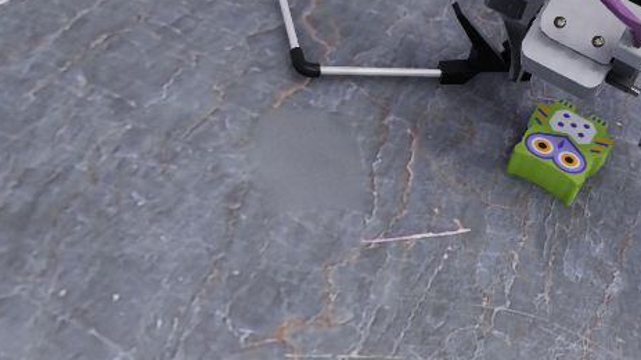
Depth to the green owl toy block @ column 551, row 148, please. In inches, please. Number only. -> 22.9
teleop here, will the green owl toy block @ column 551, row 148 fit between the pads at 1 inch open? -> no
